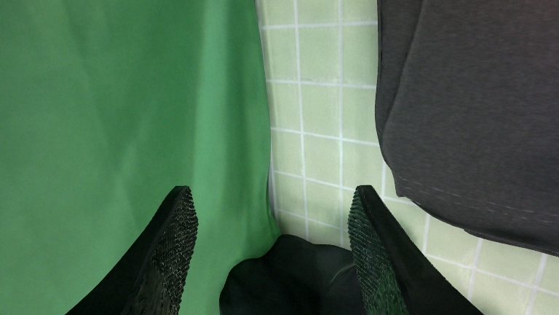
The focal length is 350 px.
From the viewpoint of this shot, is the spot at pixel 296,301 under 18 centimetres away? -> No
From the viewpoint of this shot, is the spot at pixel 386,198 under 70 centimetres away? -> Yes
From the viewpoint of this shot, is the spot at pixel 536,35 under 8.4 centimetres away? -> No
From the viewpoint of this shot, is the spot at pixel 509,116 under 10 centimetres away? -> No
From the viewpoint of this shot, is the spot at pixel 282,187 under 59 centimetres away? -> Yes
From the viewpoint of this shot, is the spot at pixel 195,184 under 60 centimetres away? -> Yes
